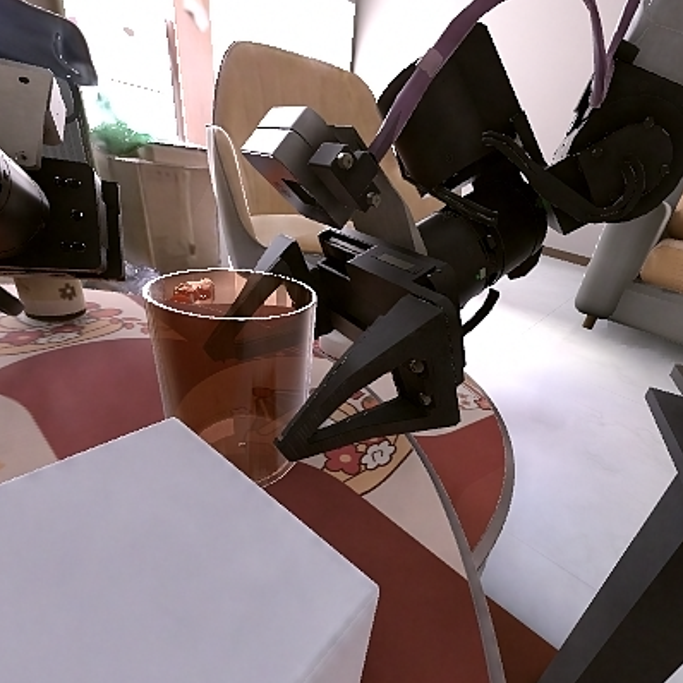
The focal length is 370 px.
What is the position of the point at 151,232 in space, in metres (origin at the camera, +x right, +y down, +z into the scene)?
(-0.694, -0.409, 1.603)

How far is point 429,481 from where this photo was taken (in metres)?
0.194

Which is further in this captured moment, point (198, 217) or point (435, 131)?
point (198, 217)

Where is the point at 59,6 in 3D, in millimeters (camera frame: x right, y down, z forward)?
(-884, -1087, 1461)

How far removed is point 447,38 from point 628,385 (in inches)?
57.63

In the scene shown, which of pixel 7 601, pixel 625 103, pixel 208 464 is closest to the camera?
pixel 7 601

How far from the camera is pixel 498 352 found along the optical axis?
1.312 metres

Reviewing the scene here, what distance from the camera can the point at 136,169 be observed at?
153.1 cm

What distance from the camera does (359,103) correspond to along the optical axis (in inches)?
41.10

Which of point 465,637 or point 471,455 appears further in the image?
point 471,455

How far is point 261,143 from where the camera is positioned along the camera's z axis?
15.8 centimetres

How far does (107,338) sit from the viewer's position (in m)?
0.319

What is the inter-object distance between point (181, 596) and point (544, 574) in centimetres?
70.4

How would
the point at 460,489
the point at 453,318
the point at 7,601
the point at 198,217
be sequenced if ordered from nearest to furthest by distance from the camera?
the point at 7,601 → the point at 453,318 → the point at 460,489 → the point at 198,217

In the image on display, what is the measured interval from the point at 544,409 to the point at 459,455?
880 mm

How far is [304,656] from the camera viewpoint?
0.069 metres

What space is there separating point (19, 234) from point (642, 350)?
1.961 m

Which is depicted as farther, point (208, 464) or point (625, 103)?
point (625, 103)

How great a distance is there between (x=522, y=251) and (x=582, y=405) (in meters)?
1.067

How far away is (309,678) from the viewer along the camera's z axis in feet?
0.220

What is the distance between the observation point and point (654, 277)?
4.403ft

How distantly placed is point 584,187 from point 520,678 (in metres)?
0.596

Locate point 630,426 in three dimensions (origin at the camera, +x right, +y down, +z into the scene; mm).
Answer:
(862, 252, 944)
